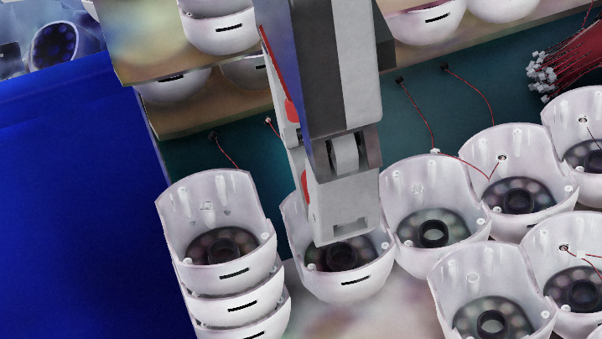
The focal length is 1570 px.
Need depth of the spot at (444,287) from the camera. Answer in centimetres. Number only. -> 97.5
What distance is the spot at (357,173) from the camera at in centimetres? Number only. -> 86.9
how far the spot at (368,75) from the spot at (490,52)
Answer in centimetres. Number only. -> 35.5
